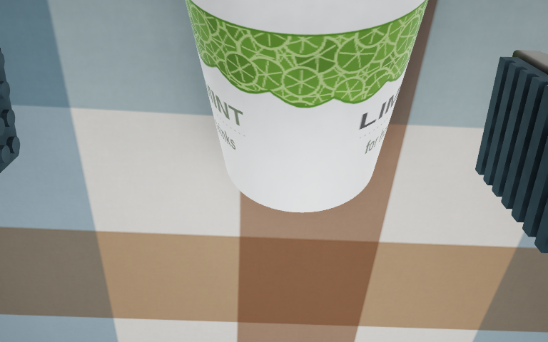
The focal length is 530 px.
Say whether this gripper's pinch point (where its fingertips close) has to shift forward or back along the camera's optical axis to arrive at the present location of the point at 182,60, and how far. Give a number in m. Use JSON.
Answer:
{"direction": "forward", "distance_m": 0.079}

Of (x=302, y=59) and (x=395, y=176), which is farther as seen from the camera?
(x=395, y=176)

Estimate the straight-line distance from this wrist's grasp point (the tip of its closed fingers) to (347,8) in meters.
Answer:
0.03

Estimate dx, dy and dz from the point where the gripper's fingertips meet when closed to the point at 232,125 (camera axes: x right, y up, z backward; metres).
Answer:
(-0.008, -0.005, -0.038)

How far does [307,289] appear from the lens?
0.27m

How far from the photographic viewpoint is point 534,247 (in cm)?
24.7

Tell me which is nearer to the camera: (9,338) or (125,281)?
(125,281)

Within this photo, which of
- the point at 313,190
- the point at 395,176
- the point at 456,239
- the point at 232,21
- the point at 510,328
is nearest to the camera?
the point at 232,21

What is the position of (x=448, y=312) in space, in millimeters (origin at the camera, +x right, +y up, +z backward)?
(90, -73, -276)

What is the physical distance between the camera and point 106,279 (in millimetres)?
260

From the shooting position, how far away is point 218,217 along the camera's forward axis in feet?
0.77

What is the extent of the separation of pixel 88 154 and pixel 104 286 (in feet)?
0.26

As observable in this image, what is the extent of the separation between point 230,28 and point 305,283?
0.17 m

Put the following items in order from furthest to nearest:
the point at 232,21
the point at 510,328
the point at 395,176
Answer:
the point at 510,328
the point at 395,176
the point at 232,21

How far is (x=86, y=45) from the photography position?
18.6 cm

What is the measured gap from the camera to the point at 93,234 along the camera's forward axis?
0.792ft

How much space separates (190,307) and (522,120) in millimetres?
221

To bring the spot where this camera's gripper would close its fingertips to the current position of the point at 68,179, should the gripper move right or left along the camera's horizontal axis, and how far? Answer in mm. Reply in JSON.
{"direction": "left", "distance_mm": 82}

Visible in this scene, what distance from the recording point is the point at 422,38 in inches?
7.26

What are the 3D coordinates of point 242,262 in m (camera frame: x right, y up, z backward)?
(-0.015, -0.044, -0.253)

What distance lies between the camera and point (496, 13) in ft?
0.59

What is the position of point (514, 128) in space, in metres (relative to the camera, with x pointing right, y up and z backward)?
(0.039, 0.007, -0.087)

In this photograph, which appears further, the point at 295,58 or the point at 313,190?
the point at 313,190

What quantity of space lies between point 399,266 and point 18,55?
0.610 feet

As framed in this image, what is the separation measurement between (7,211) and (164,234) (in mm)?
68

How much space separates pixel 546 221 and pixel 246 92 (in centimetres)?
7.8

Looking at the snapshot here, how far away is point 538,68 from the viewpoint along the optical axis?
85mm
